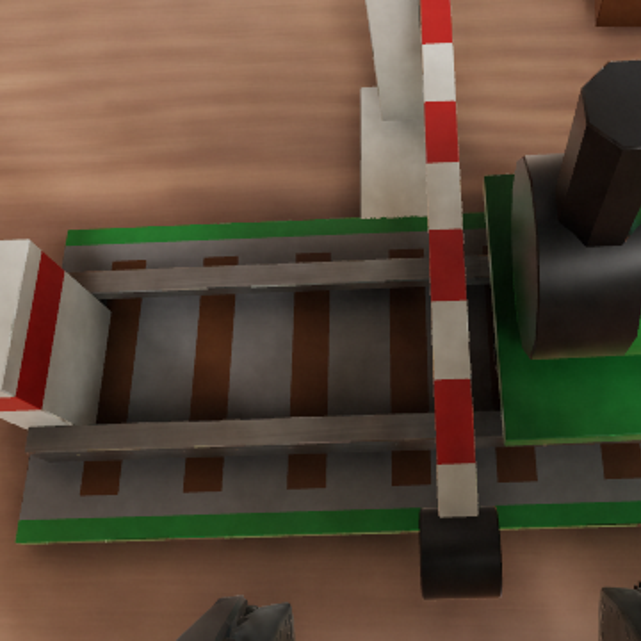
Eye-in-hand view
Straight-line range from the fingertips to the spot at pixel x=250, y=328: 10.6 cm.
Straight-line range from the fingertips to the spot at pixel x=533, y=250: 5.7 cm.
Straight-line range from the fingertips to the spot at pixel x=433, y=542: 1.7 cm.
